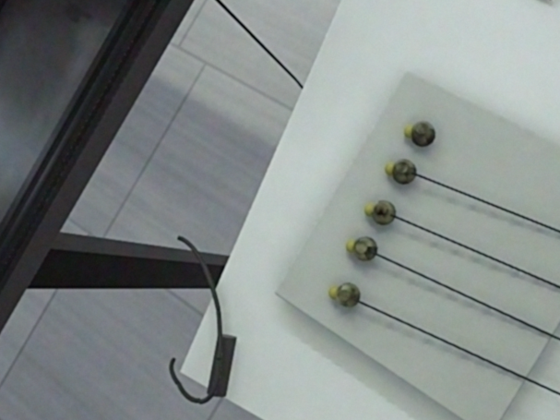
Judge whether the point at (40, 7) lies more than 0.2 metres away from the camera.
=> Yes.
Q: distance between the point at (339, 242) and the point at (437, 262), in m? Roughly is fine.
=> 0.07 metres.
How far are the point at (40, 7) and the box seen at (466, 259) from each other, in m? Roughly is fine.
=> 0.44 metres.
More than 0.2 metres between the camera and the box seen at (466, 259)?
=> Yes.
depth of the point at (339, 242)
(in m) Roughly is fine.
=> 0.39 metres.
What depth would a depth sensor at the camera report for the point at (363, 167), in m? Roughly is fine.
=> 0.39 metres.
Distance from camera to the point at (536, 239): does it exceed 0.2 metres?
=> Yes.
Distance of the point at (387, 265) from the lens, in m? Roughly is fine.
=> 0.37 metres.
